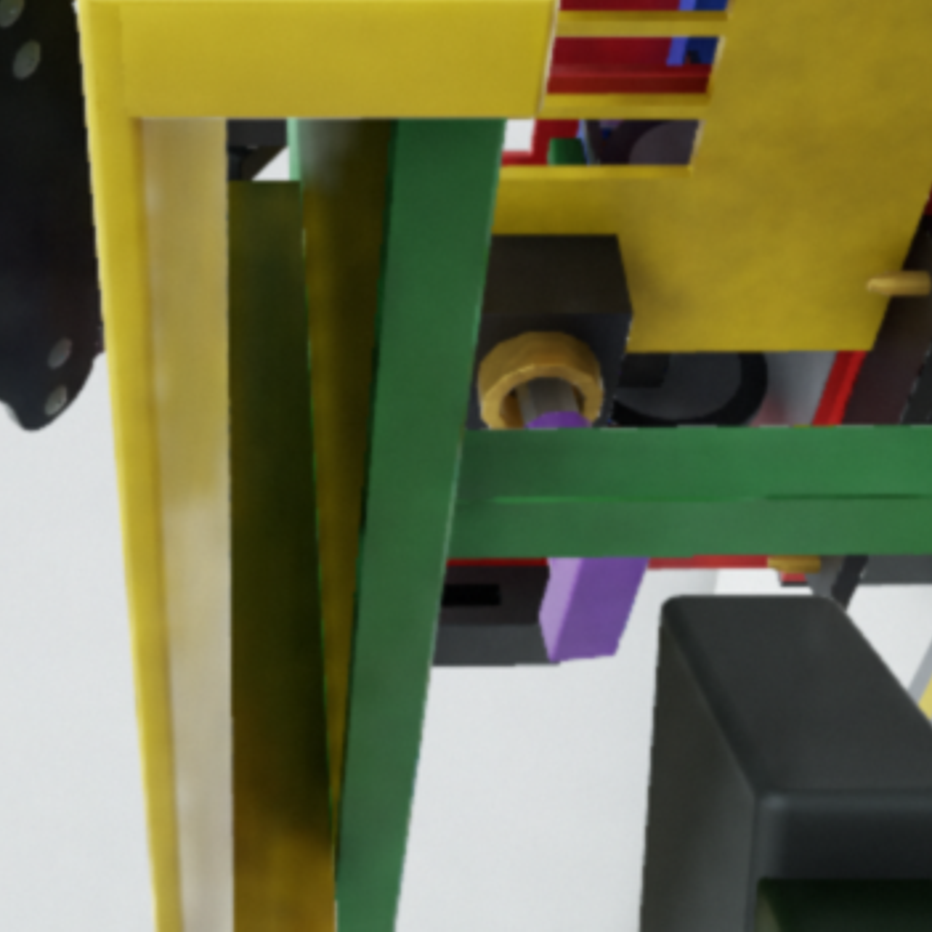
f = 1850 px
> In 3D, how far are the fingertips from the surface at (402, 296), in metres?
0.03 m.
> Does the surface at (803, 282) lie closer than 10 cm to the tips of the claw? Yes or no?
No.
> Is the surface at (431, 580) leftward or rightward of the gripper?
Right.
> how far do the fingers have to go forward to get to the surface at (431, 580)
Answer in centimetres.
3 cm.
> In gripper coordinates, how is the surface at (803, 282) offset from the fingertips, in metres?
Right 0.10 m, down 0.04 m, forward 0.27 m.
